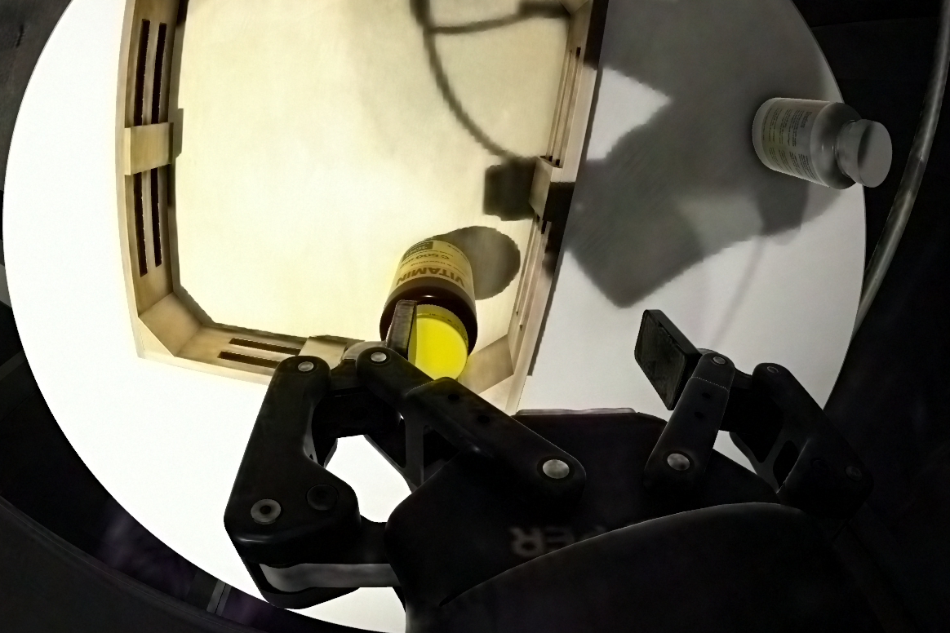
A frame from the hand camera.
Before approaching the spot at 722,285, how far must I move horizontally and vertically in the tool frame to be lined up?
The gripper should go 7.4 inches to the right and 1.6 inches down.
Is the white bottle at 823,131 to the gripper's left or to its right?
I'd say right.
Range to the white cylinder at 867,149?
6.5 inches.
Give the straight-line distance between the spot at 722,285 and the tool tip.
approx 9.2 inches
